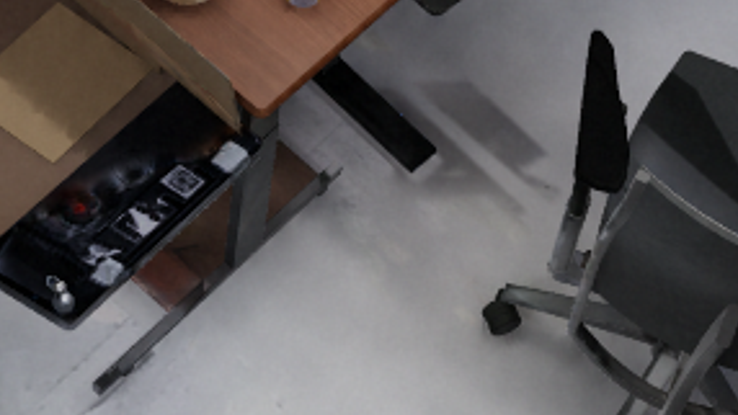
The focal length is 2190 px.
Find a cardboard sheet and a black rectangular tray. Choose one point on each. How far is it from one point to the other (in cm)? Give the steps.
Cardboard sheet: pixel (91, 76), depth ≈ 356.3 cm
Black rectangular tray: pixel (101, 235), depth ≈ 338.0 cm
Offset across the image ≈ 25.5 cm
Depth offset = 356.3 - 338.0 = 18.3 cm
Total distance = sqrt(offset across the image^2 + depth offset^2) = sqrt(25.5^2 + 18.3^2) = 31.4 cm
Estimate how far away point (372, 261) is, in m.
4.194
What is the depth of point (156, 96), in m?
3.573
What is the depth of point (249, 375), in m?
4.034
